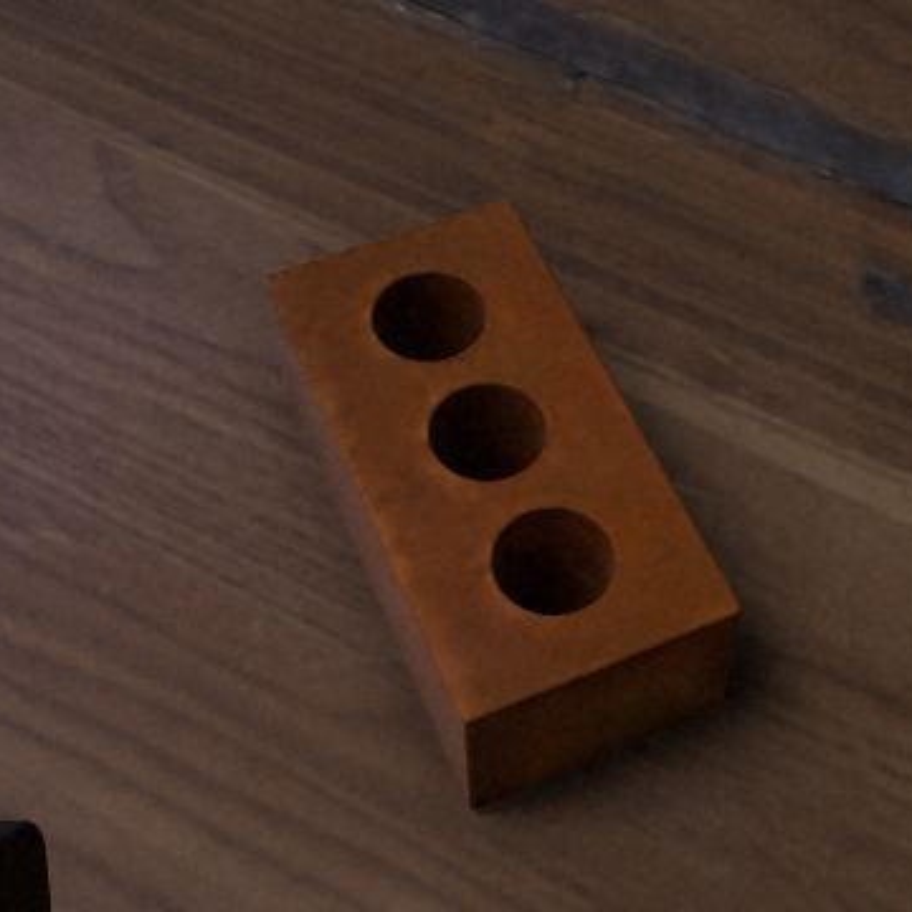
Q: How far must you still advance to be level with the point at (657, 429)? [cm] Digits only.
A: 23.9
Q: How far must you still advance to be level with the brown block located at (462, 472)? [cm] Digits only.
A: 21.6
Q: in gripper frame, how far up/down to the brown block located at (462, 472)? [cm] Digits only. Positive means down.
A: 2.3
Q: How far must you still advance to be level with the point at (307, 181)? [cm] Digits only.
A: 28.2
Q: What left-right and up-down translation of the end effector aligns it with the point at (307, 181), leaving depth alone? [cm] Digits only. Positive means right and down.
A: -8.0, -2.8
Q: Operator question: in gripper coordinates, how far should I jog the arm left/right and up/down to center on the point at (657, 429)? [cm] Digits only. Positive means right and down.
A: -0.3, 1.9
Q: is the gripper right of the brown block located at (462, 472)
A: yes
